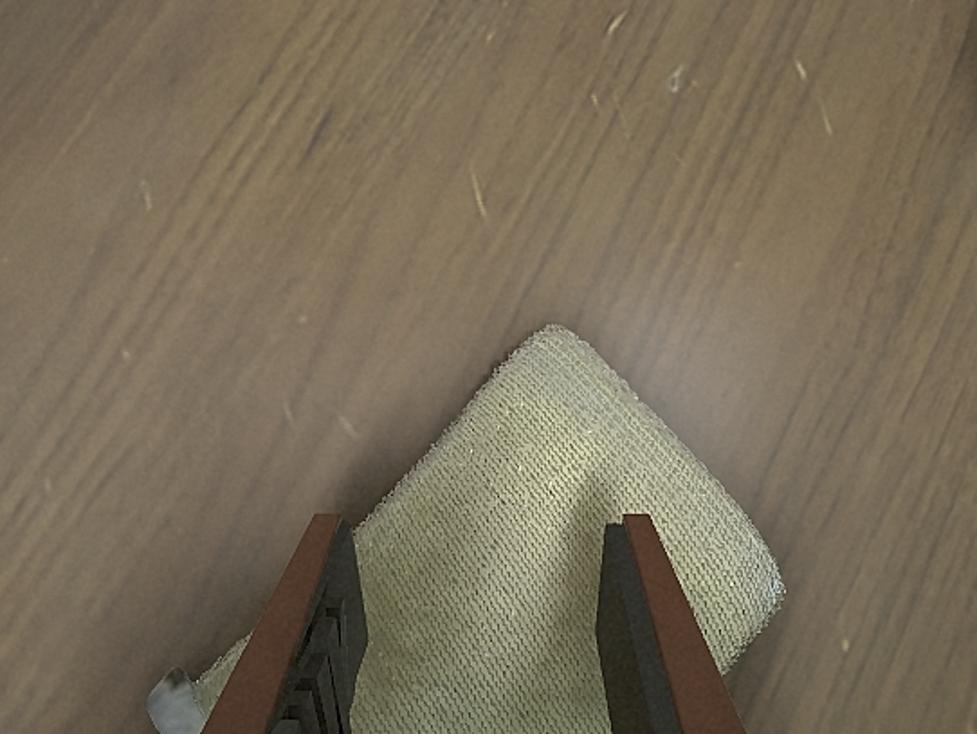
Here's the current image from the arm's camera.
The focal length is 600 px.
how much distance between gripper fingers and the spot at (x=467, y=491)
Report lengths in inches. A rough figure will do. Tell me briefly.
1 inch from the fingertips.

What distance separates the spot at (x=649, y=442) from the camera in inches? A rough figure will do. Tell me briefly.
Somewhere near 5 inches.

Is the spot at (x=534, y=273) leftwards compared to the claw? Return a boolean.
False

Is the spot at (x=649, y=442) to the gripper's left or to its right? Tell me briefly.
Right, no doubt.

